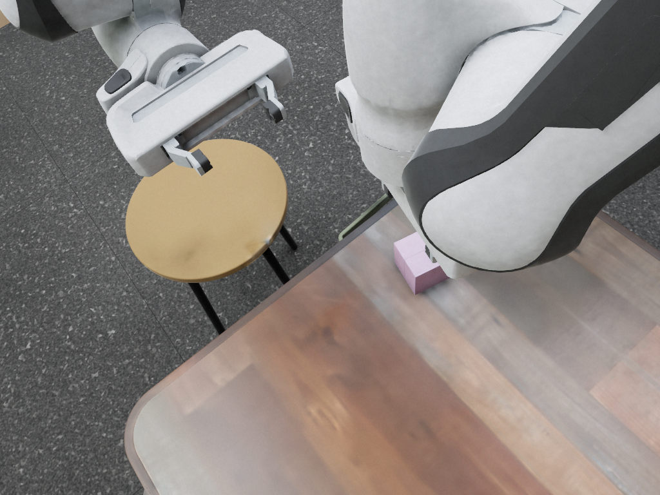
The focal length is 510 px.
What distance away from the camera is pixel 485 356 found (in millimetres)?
556

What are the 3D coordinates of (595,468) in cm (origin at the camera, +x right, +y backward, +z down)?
(25.3, -49.1, 21.2)

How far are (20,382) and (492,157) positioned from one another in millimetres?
1511

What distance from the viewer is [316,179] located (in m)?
1.558

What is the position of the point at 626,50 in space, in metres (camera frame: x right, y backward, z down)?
(0.100, -0.173, -0.066)

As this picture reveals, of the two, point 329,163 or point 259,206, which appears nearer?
point 259,206

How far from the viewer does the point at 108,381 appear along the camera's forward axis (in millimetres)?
1342

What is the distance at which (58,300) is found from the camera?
4.867 ft

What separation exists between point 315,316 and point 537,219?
39.3cm

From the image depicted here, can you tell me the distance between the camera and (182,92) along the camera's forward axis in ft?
1.752

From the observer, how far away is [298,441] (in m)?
0.542

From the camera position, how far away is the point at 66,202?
65.34 inches

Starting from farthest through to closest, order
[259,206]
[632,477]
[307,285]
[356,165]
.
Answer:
[356,165] → [259,206] → [307,285] → [632,477]

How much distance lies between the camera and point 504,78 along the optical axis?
26.6 cm

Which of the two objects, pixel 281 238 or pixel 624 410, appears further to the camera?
pixel 281 238

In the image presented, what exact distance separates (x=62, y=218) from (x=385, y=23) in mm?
1604

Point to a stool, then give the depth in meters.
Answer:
[187,232], 0.987 meters

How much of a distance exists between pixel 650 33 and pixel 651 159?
54mm
